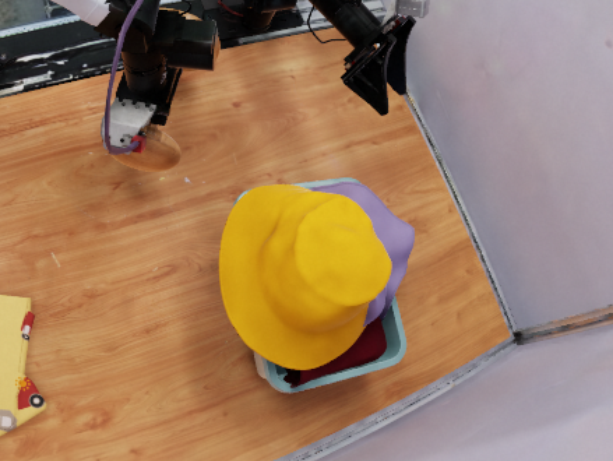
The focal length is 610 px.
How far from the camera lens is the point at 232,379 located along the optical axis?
0.924 meters

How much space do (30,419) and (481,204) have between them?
0.918m

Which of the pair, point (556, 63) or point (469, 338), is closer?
point (556, 63)

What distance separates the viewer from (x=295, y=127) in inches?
42.61

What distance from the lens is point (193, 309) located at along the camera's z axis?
36.68 inches

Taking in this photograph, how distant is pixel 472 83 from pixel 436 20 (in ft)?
0.485

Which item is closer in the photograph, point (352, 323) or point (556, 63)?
point (352, 323)

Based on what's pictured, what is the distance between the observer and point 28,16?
0.953 metres

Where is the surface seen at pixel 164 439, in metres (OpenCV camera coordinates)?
(-0.203, 0.320, 0.863)

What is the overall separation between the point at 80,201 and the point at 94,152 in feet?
0.288

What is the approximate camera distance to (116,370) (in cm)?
86.5

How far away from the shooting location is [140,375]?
2.874 ft

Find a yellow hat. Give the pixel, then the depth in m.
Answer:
(291, 243), 0.736 m

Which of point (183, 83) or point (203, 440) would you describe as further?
point (183, 83)

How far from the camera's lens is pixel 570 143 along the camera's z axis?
0.960 metres

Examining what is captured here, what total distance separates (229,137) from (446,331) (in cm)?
52.1

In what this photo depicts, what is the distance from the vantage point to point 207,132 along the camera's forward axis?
40.15 inches

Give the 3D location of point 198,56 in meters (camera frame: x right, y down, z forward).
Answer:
(-0.132, -0.214, 0.718)
